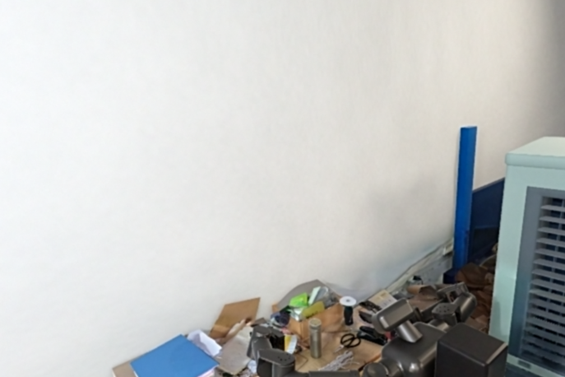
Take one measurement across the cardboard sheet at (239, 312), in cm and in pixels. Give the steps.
Actual size ≈ 32.5 cm
Edge pixels: (208, 334), (259, 300)
Apparent size = √((259 - 208)² + (334 - 300)²) = 61 px
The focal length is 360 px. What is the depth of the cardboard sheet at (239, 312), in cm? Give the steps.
Distance = focal length · actual size / apparent size = 360 · 32.5 / 61 = 191.8 cm
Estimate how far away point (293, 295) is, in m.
2.096
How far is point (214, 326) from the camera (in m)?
1.853
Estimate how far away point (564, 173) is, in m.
1.634
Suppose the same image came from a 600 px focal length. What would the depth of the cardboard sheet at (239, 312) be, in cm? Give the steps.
Distance = focal length · actual size / apparent size = 600 · 32.5 / 61 = 319.7 cm
